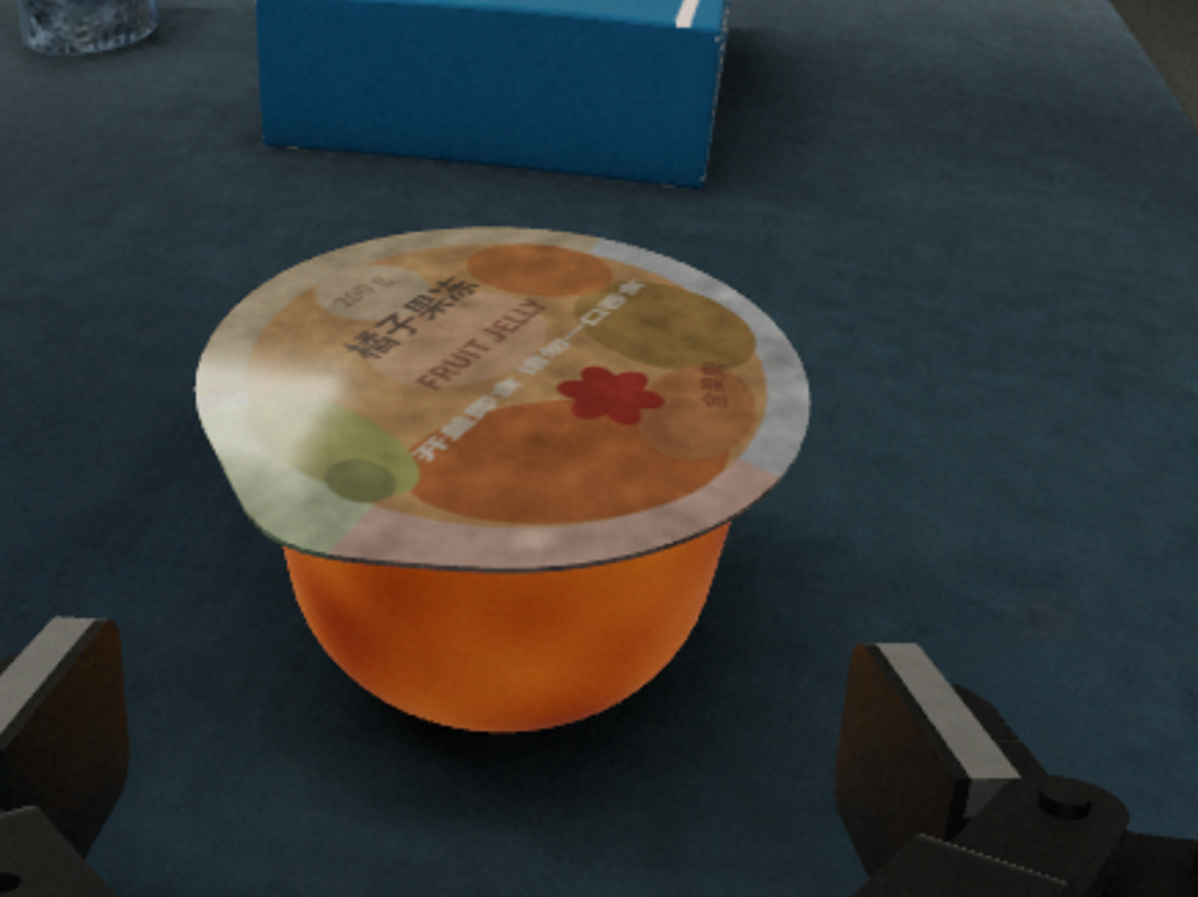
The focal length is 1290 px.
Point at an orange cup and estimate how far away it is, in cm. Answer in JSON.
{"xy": [523, 506], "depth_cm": 16.0}
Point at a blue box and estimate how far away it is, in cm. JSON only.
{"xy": [404, 6], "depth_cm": 35.1}
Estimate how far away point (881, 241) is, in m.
0.349
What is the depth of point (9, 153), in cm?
38.6
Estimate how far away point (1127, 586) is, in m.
0.235
